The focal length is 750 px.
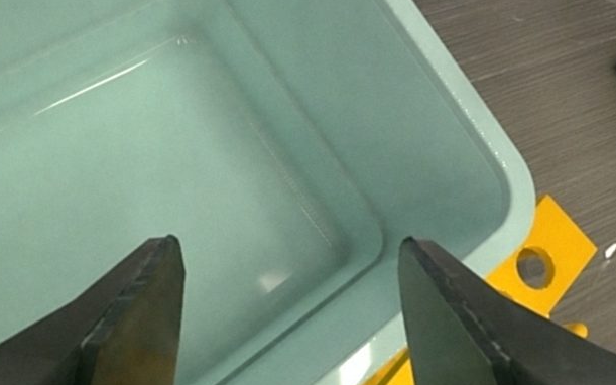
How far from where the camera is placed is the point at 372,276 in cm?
36.9

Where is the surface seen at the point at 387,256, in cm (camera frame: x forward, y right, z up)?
(38.5, 4.1, -3.3)

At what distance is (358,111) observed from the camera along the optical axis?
0.361 meters

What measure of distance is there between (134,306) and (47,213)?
0.290 meters

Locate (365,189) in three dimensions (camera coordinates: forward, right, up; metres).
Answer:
(0.390, 0.030, 0.001)

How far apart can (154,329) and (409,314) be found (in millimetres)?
48

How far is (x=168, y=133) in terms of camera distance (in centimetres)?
41.2

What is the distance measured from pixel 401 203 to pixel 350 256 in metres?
0.061

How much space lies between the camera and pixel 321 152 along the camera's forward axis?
39.8 cm

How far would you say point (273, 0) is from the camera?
366mm

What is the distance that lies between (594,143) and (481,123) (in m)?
0.242

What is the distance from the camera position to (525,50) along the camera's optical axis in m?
0.517

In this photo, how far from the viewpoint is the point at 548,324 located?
3.87 inches

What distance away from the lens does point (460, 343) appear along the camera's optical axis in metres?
0.102

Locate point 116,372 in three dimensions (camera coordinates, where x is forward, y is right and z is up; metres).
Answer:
(0.101, -0.026, -0.024)

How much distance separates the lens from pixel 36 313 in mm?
366
